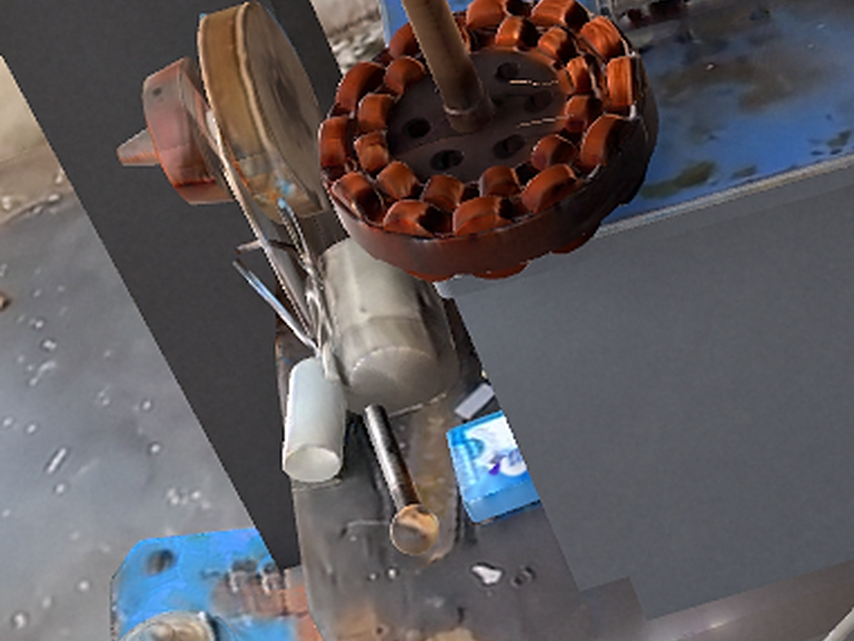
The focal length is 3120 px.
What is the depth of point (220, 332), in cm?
178.7
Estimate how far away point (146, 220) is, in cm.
171.8
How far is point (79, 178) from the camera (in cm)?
168.8
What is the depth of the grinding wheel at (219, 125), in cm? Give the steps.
Actual size ≈ 10.6 cm
Edges: (119, 154), (315, 98)
Size in the image = √((315 − 119)² + (154 − 98)²) = 204 px
Distance from the camera = focal length × actual size / size in the image = 3120 × 10.6 / 204 = 162.1 cm
